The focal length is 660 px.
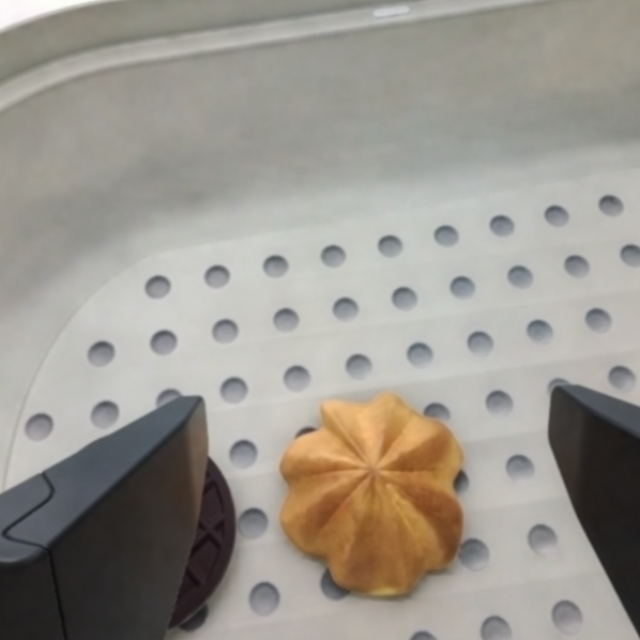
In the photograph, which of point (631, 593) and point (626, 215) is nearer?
point (631, 593)

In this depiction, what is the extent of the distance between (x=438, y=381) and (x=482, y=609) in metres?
0.052

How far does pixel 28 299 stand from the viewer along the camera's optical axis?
0.175m

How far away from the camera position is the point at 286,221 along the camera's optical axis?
18.5 cm

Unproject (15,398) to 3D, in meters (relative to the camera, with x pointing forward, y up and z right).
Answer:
(0.166, -0.020, -0.077)

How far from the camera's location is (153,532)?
8.2 cm

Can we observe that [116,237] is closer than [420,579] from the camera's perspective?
No

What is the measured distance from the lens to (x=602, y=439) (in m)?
0.090

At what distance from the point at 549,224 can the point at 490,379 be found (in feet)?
0.163

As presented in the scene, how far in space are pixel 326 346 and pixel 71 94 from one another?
0.290 feet

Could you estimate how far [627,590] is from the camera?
0.087 m

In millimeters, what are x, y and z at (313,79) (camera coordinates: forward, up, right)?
(170, 63, -2)

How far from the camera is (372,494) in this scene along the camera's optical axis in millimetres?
140

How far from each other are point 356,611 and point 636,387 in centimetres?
8.6

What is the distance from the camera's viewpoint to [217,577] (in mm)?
142

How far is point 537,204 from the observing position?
0.184 m

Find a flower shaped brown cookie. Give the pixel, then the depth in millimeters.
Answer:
(397, 521), 139 millimeters

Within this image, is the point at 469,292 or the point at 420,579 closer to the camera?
the point at 420,579
